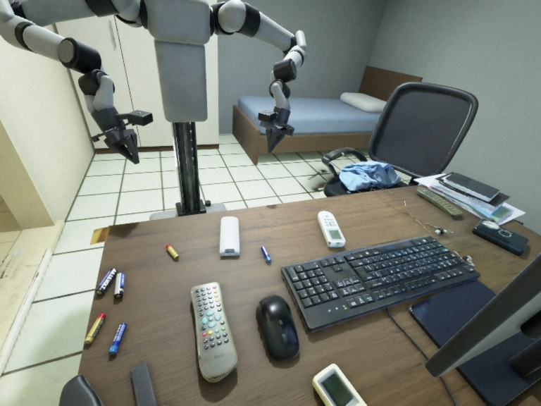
The black pouch at column 518, row 248 is at a depth of 25.9 in.
The depth gap between the black mouse at column 272, row 317 and the farther black keyboard at column 313, row 282 is 3.5 in.
The point at column 300, row 254 lies at roughly 22.8 in from the camera.
